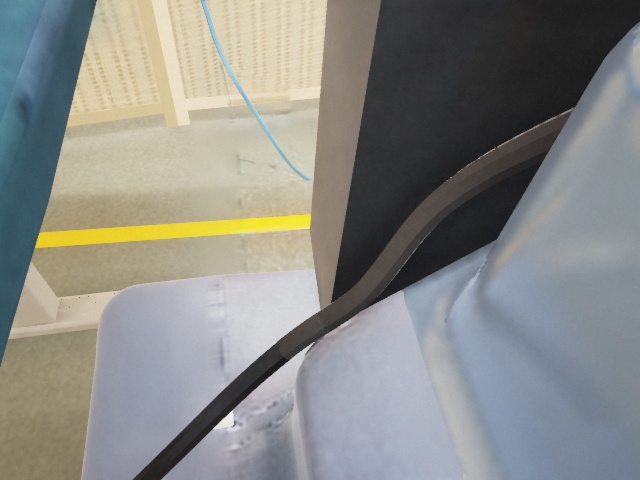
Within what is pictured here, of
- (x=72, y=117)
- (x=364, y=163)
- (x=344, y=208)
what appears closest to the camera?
(x=364, y=163)

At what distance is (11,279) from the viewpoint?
0.10 meters

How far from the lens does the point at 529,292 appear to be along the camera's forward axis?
0.16 meters

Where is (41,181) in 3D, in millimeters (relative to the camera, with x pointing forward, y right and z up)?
(116, -70, 15)

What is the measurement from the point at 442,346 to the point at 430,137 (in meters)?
0.12

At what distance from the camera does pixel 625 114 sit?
114 millimetres

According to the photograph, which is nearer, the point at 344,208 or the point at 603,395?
the point at 603,395

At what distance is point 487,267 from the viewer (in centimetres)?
19.2

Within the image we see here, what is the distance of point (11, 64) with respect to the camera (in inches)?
4.50

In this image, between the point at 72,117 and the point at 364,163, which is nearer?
the point at 364,163

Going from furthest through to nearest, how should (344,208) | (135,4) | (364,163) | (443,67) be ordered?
1. (135,4)
2. (344,208)
3. (364,163)
4. (443,67)

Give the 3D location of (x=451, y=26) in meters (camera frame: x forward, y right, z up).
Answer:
(0.208, 0.060, 0.097)

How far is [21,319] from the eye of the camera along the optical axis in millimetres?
849

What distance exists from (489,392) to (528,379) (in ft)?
0.11

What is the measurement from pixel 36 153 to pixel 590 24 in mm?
236

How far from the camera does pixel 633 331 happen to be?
0.12 m

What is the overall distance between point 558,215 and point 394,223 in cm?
17.6

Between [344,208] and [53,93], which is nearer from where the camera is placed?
[53,93]

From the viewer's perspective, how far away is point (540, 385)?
16.0 centimetres

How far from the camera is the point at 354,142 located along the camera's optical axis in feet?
0.86

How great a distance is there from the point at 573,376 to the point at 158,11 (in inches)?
45.99

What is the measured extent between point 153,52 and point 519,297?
1176 millimetres

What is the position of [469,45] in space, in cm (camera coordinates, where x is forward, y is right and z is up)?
(21.6, 7.1, 9.2)
